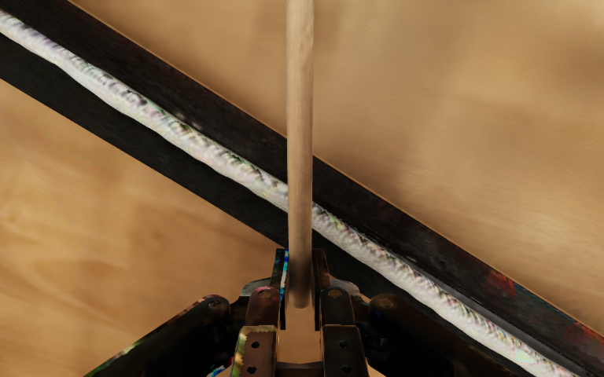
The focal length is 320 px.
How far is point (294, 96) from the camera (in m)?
0.131
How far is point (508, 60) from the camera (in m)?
0.229
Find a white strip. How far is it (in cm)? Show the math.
Location: (200, 151)
Edges: (137, 120), (150, 99)
Size in the image = √((150 − 137)² + (120 − 99)²) = 25 px
True size ≈ 1.6 cm
Distance = focal length × true size ÷ size in the image = 320 × 1.6 ÷ 25 = 20.5 cm
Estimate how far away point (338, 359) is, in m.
0.089
